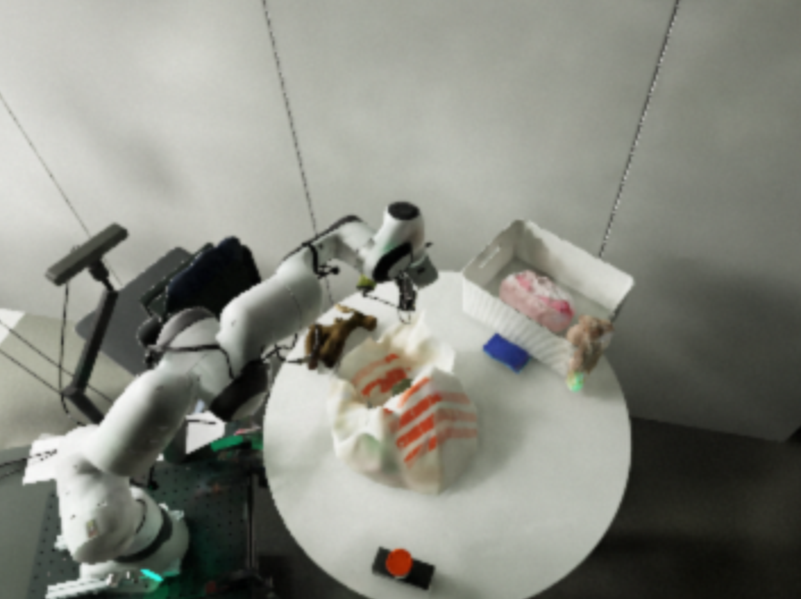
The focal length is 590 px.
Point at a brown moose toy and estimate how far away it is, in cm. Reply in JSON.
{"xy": [336, 336], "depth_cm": 156.0}
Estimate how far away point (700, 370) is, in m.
2.299
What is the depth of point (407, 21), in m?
1.461
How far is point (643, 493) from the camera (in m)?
2.428
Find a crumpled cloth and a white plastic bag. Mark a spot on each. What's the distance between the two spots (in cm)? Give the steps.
Crumpled cloth: pixel (588, 334), depth ≈ 142.9 cm
White plastic bag: pixel (423, 420), depth ≈ 136.2 cm
Gap in the image plane ≈ 44.2 cm
Depth gap = 142.9 - 136.2 = 6.7 cm
Total distance = sqrt(gap in the image plane^2 + depth gap^2) = sqrt(44.2^2 + 6.7^2) = 44.7 cm
